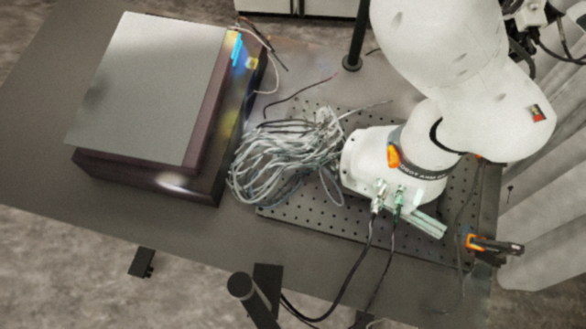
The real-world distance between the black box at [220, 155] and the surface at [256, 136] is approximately 12 cm.
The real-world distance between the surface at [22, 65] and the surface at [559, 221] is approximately 158 cm.
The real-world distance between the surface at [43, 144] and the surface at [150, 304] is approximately 102 cm.
